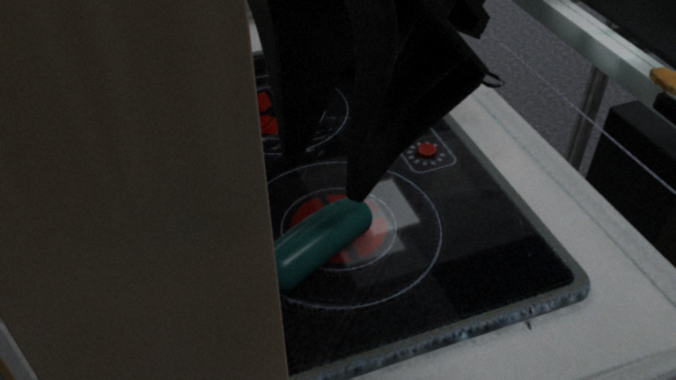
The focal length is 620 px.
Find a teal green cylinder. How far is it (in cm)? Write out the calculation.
Pixel: (315, 240)
Edges: (301, 221), (330, 258)
Span in the image = √((330 − 301)² + (258 − 221)²) = 47 px
Physical span ≈ 2.3 cm
Depth = focal length × physical span / span in the image = 620 × 2.3 / 47 = 30.3 cm
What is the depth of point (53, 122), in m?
0.129
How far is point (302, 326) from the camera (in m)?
0.282
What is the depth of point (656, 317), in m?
0.289
